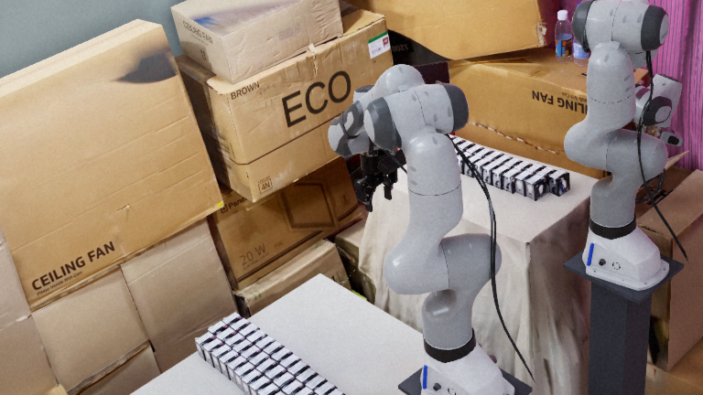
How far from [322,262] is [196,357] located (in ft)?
1.90

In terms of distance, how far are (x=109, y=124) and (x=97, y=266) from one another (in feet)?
1.34

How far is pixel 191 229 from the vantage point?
2.84m

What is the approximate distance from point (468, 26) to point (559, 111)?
0.39m

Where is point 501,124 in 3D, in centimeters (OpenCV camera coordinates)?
(48.1, -23.4, 305.9)

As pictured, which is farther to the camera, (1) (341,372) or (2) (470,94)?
(2) (470,94)

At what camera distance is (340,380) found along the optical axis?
2570 millimetres

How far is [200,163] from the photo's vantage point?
2.77m

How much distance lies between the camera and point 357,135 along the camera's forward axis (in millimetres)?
2237

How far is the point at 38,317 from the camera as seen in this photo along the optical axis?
8.605ft

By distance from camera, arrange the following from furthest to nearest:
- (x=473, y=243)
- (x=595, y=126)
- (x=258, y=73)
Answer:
(x=258, y=73) → (x=595, y=126) → (x=473, y=243)

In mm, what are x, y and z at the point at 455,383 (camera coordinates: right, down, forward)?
(230, 412, 2108)

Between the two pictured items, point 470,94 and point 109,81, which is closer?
point 109,81

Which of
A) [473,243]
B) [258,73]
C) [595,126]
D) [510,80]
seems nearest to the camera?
[473,243]

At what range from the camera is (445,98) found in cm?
193.6

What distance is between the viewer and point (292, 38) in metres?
2.74

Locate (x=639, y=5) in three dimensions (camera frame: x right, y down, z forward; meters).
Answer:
(0.649, -0.434, 2.146)

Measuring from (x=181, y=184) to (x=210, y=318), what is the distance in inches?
18.93

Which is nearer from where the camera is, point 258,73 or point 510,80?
point 258,73

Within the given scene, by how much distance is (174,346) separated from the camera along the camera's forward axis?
2946 millimetres

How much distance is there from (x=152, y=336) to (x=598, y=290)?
4.324ft

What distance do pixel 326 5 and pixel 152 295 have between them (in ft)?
3.28

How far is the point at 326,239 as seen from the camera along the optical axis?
326.2 centimetres
